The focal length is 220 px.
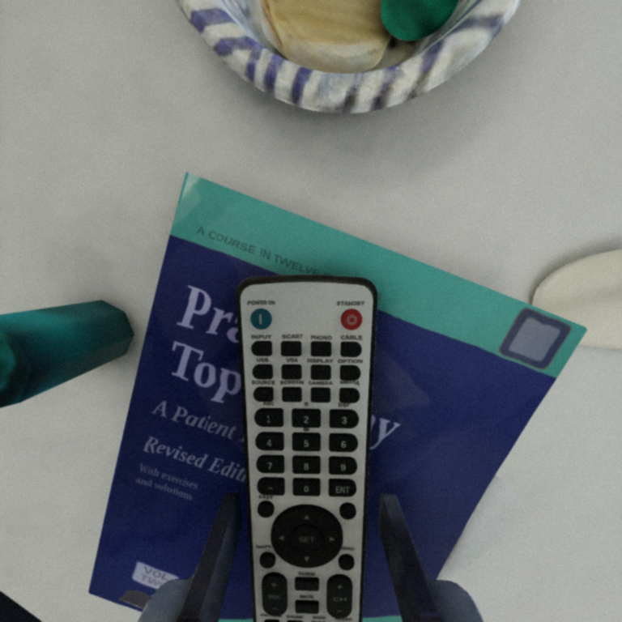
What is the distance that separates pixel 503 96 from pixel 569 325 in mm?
123

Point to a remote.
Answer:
(313, 355)

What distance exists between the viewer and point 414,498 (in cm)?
11.3

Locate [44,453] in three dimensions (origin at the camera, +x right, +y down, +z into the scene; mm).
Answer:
(-194, 104, 163)

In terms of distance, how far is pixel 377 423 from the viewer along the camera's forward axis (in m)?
0.106

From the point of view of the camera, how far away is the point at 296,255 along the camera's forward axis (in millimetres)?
92

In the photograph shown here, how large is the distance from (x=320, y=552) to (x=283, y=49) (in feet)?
0.737

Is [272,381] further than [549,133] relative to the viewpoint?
No

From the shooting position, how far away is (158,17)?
0.372 feet

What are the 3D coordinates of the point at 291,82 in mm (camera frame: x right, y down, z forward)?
(-8, -88, 86)

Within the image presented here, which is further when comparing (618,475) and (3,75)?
(618,475)

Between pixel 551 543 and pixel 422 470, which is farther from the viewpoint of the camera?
pixel 551 543

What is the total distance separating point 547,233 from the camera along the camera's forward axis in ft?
0.432

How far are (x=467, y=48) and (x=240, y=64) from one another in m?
0.086

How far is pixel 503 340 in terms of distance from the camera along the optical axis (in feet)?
0.321

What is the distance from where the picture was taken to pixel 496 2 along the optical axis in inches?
3.19

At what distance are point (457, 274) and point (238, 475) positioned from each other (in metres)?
0.166

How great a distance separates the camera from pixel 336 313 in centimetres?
7.7
